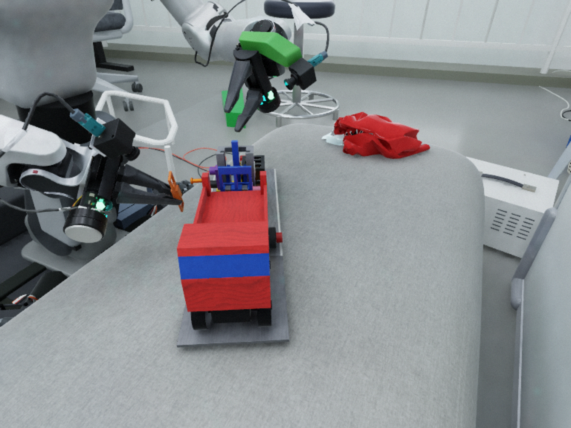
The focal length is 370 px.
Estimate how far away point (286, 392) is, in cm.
34.7
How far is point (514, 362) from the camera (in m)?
0.79
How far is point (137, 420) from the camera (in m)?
0.32
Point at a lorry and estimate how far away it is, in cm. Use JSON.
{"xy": [222, 229], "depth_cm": 34.1}
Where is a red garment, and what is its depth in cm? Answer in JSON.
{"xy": [372, 140], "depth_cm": 76.1}
